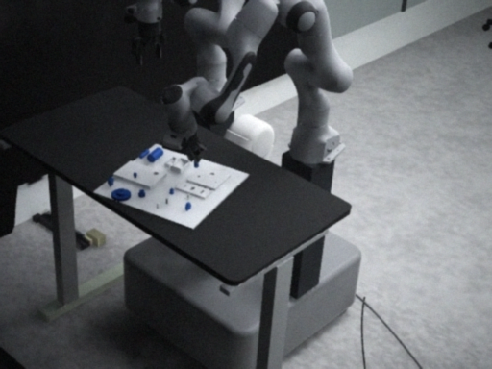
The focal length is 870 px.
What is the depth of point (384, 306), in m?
3.943
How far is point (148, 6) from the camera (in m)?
2.924
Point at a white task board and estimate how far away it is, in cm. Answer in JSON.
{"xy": [206, 181], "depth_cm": 295.3}
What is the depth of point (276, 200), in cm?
290.5
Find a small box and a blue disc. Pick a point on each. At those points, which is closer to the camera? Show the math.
Small box: pixel (97, 240), depth ≈ 416.3 cm
Blue disc: pixel (119, 194), depth ≈ 283.6 cm
Compare the depths: 283.6 < 416.3
Closer: blue disc
